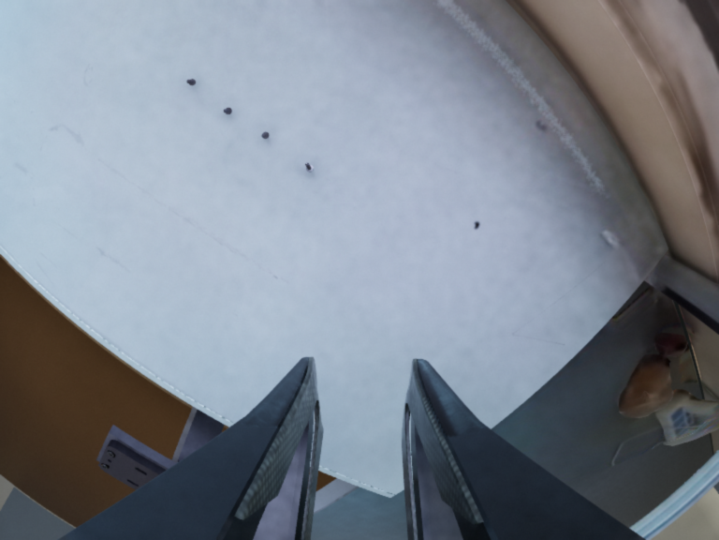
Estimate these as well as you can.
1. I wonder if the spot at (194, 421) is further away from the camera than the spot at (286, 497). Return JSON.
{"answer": true}
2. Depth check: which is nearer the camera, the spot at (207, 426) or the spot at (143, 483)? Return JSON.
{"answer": "spot at (143, 483)"}
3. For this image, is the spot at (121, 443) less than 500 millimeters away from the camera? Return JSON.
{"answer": true}
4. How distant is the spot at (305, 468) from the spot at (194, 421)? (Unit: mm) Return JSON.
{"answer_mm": 398}
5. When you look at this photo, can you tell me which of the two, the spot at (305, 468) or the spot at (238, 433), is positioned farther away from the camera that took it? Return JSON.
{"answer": "spot at (305, 468)"}
